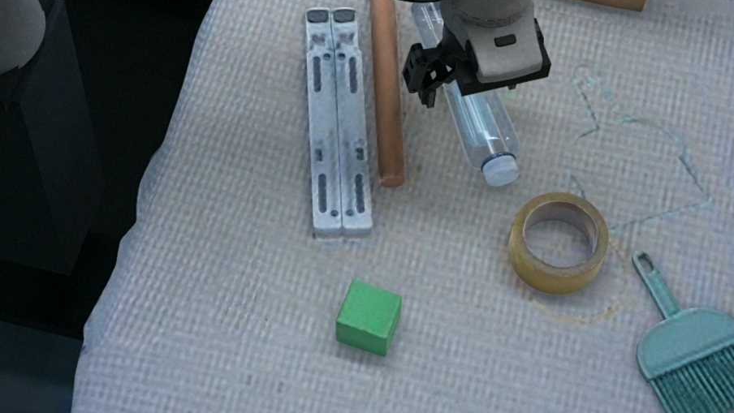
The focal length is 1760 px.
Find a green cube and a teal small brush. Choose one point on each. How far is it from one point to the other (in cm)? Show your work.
Green cube: pixel (372, 332), depth ≈ 174.4 cm
Teal small brush: pixel (672, 344), depth ≈ 179.7 cm
Gap in the image plane ≈ 30.6 cm
Depth gap = 179.7 − 174.4 = 5.3 cm
Total distance = √(gap in the image plane² + depth gap²) = √(30.6² + 5.3²) = 31.1 cm
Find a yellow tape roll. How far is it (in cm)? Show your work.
Pixel: (585, 270)
Edges: (541, 291), (574, 194)
Size in pixels = √((574 − 541)² + (291 − 194)²) = 102 px
Real size ≈ 10.7 cm
Depth = focal length × real size / size in pixels = 1760 × 10.7 / 102 = 184.6 cm
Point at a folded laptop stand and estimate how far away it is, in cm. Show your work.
Pixel: (349, 87)
Edges: (308, 122), (366, 119)
Size in pixels = √((366 − 308)² + (122 − 119)²) = 58 px
Real size ≈ 6.2 cm
Depth = focal length × real size / size in pixels = 1760 × 6.2 / 58 = 188.1 cm
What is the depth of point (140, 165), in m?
2.522
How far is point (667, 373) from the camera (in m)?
1.782
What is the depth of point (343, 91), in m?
1.917
